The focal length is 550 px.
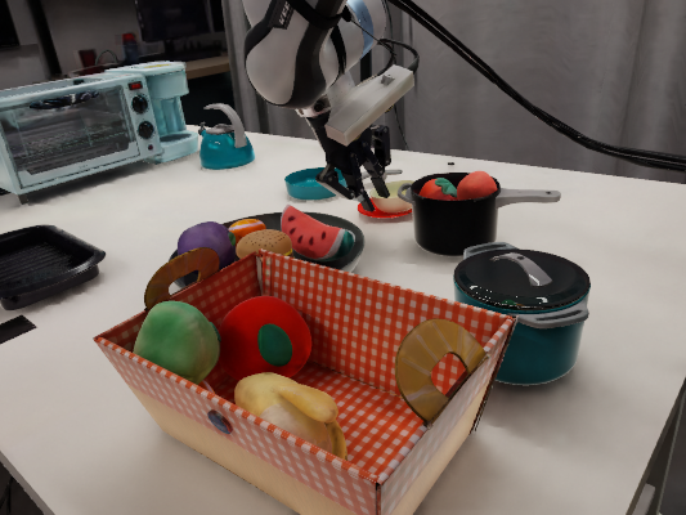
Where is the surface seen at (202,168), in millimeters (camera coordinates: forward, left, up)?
(1214, 311, 198)

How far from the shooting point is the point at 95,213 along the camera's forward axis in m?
0.999

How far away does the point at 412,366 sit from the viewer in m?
0.322

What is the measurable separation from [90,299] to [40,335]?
0.082 metres

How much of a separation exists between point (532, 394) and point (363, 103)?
397mm

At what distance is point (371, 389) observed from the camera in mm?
476

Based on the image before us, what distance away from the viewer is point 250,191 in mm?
1033

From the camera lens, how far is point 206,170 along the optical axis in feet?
3.909

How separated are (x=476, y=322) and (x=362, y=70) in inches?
35.33

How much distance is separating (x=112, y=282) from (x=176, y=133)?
2.405 feet

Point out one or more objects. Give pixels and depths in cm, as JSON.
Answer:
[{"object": "teal toy kettle", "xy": [211, 146], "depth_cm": 117.2}, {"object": "light blue toaster oven", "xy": [39, 120], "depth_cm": 104.4}, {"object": "red plush fruit", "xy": [250, 327], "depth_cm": 44.9}, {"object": "black baking tray", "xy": [22, 273], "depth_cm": 77.2}]

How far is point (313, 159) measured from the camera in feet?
3.931

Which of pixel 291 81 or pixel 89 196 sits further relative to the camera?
pixel 89 196

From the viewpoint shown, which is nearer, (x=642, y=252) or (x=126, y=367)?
(x=126, y=367)

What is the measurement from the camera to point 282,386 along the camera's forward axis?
1.279 feet

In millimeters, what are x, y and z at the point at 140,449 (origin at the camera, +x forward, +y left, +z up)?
(445, 165, -157)

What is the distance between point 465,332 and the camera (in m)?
0.360

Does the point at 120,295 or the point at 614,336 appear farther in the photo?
the point at 120,295
